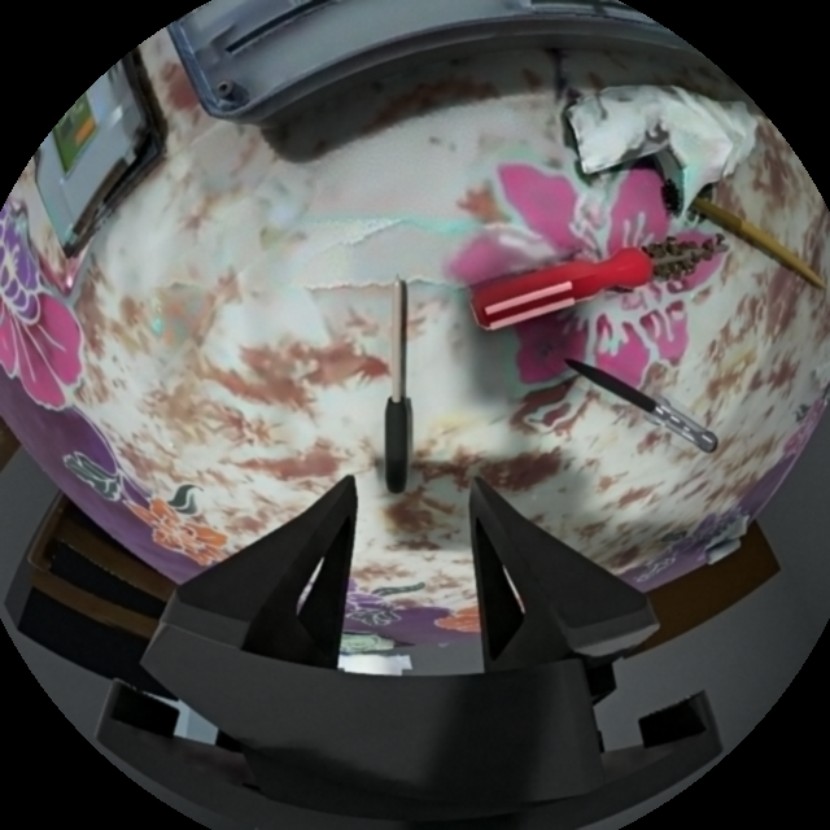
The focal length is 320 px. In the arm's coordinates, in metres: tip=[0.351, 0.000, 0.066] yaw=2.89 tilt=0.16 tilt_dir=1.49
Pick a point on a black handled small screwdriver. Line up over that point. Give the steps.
Black handled small screwdriver: pixel (396, 468)
Where the gripper would land: (412, 447)
Error right in the picture ≈ -0.007 m
Error up in the picture ≈ -0.003 m
Picture right, in the arm's axes = (cos(yaw), sin(yaw)) = (cos(2.89), sin(2.89)) = (-0.969, 0.249)
Picture up, in the arm's axes = (-sin(yaw), cos(yaw)) = (-0.249, -0.969)
Move = error right × picture right + error up × picture up = -0.007 × (-0.969, 0.249) + (-0.003) × (-0.249, -0.969) = (0.008, 0.001) m
Goal = tip + move = (0.351, 0.000) + (0.008, 0.001) = (0.359, 0.001) m
Distance to move = √(0.008² + 0.001²) = 0.008 m
Lined up already (within 0.02 m)? 0.008 < 0.02, so yes
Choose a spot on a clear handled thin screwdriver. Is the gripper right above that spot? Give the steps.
Clear handled thin screwdriver: pixel (654, 406)
Where the gripper would land: (412, 447)
Error right in the picture ≈ 0.102 m
Error up in the picture ≈ 0.028 m
Picture right, in the arm's axes = (cos(yaw), sin(yaw)) = (cos(2.89), sin(2.89)) = (-0.969, 0.249)
Picture up, in the arm's axes = (-sin(yaw), cos(yaw)) = (-0.249, -0.969)
Move = error right × picture right + error up × picture up = 0.102 × (-0.969, 0.249) + 0.028 × (-0.249, -0.969) = (-0.106, -0.002) m
Goal = tip + move = (0.351, 0.000) + (-0.106, -0.002) = (0.245, -0.002) m
Distance to move = √((-0.106)² + (-0.002)²) = 0.106 m
Lined up (within 0.02 m)? 0.106 ≥ 0.02, so no
